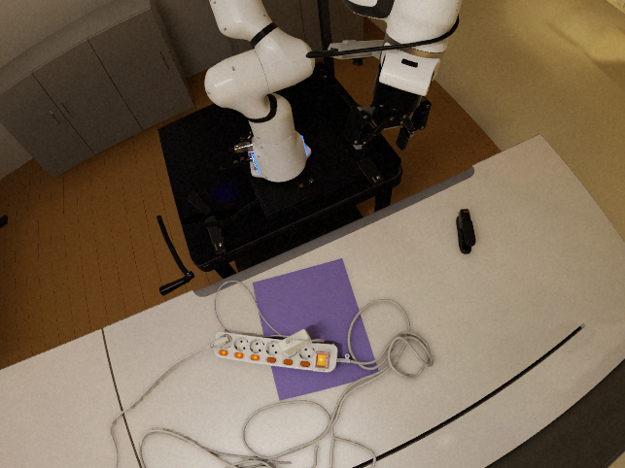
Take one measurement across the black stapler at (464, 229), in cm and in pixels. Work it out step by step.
True size ≈ 12.7 cm
Edges: (461, 208), (469, 253)
Size in the image = √((469 - 461)² + (253 - 208)²) = 46 px
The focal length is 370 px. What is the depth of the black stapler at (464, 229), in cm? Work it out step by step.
Depth = focal length × true size / size in the image = 370 × 12.7 / 46 = 102.2 cm
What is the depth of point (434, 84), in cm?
230.4
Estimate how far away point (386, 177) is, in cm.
106.6
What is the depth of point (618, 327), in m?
0.793
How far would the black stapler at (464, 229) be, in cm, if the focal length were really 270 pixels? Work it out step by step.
Depth = focal length × true size / size in the image = 270 × 12.7 / 46 = 74.5 cm
